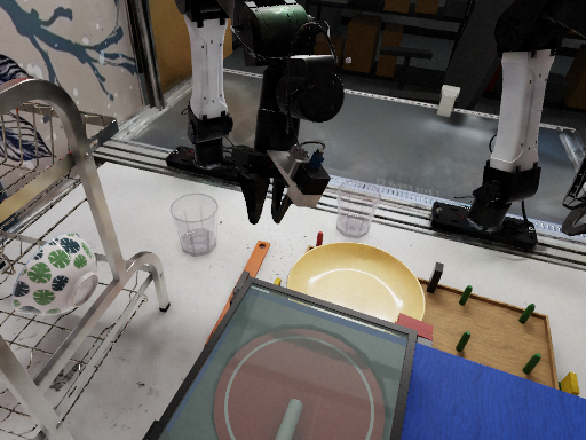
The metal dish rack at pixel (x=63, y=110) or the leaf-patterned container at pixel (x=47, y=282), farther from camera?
The leaf-patterned container is farther.
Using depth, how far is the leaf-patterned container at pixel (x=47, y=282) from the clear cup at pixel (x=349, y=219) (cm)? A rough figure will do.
It comes to 50 cm.
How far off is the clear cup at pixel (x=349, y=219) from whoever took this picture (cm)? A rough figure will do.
It's about 77 cm away.
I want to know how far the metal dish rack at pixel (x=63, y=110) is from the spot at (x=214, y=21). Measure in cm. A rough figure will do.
I'd say 42 cm.
